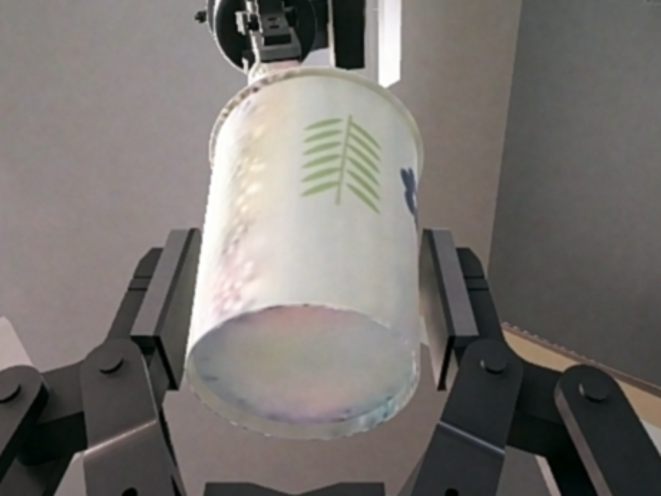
Q1. please estimate depth for the white paper cup at (x=323, y=344)
Answer in millimetres. Reply in plain English.
A1. From the viewpoint of this photo, the white paper cup at (x=323, y=344) is 118 millimeters away.

Q2. How far from the white paper cup at (x=323, y=344) is the point at (x=169, y=370), in millimetres? Reply in plain English.
A2. As the crow flies, the point at (x=169, y=370) to the white paper cup at (x=323, y=344) is 37 millimeters.

Q3. From the camera, how far is the point at (x=405, y=201), in millimetres? Reply in plain English.
A3. The distance between the lens and the point at (x=405, y=201) is 139 millimeters.

Q4. how far away is the point at (x=169, y=370) from the camera in this shot
Answer in millimetres. Reply in plain English.
A4. The point at (x=169, y=370) sits 125 millimeters from the camera.

